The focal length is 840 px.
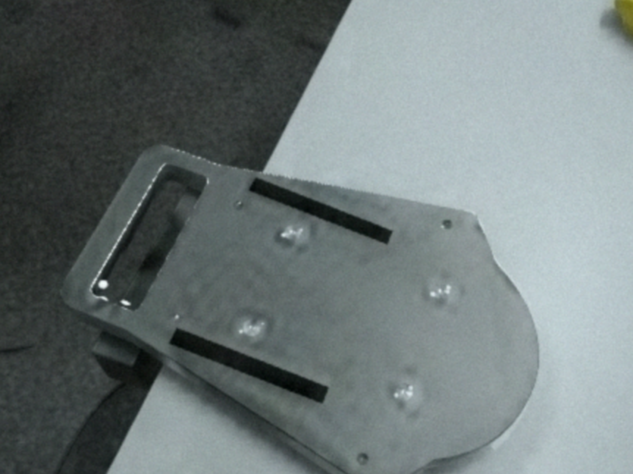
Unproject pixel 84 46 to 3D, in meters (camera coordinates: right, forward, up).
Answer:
(-0.378, 1.390, 0.312)

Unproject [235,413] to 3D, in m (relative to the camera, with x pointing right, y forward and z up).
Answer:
(-0.047, 0.496, -0.103)

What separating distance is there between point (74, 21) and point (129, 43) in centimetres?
10.2

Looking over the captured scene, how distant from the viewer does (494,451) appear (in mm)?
497

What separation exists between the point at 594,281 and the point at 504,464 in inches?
5.54

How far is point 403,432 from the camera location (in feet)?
1.565

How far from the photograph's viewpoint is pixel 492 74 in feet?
2.048

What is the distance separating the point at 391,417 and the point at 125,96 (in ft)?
3.258

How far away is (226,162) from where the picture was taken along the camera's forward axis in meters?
1.310

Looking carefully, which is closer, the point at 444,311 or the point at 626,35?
the point at 444,311

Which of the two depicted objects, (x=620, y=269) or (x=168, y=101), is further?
(x=168, y=101)

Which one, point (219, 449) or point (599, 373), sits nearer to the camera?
point (219, 449)

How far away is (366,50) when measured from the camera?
0.625m

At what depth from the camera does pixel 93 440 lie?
1.106m

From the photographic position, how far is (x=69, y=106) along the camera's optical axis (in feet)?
4.380

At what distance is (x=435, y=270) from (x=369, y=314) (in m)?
0.052

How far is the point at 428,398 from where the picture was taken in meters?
0.487
